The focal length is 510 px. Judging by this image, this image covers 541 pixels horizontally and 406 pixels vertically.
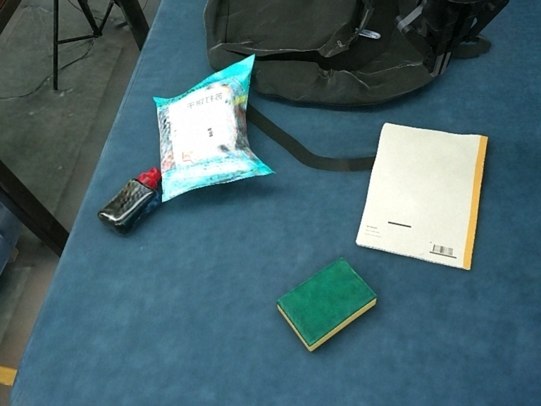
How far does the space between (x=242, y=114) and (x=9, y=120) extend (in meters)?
1.60

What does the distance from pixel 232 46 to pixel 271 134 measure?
0.568 feet

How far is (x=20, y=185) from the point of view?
1335mm

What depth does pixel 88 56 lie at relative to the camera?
216.2 cm

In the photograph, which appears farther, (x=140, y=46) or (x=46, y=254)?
(x=140, y=46)

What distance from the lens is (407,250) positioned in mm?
647

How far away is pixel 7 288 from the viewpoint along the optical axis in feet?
5.27

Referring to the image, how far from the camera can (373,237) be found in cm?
66.2

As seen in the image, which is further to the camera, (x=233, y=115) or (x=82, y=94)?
(x=82, y=94)

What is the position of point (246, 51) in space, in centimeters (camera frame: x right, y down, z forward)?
(-3.9, -24.5, 82.7)

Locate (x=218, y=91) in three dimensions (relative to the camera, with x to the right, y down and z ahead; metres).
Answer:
(-0.081, -0.172, 0.785)

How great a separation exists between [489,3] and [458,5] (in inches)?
1.95

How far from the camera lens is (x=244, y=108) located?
777 mm

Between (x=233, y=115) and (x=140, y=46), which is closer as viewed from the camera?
(x=233, y=115)

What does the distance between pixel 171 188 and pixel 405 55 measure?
0.43 meters

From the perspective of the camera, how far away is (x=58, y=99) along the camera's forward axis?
204.1 centimetres

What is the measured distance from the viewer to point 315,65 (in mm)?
816
